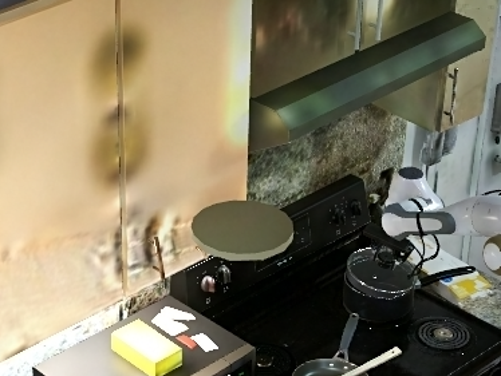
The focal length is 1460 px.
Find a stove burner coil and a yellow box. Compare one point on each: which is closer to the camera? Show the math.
Stove burner coil: pixel (444, 337), depth ≈ 419.1 cm
Yellow box: pixel (152, 352), depth ≈ 372.7 cm
Depths: 372.7 < 419.1
Closer to the camera: yellow box
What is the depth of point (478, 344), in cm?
418.0
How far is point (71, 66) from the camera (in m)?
3.096
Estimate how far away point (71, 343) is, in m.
3.970
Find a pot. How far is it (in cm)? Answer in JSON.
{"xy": [405, 303], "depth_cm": 424.4}
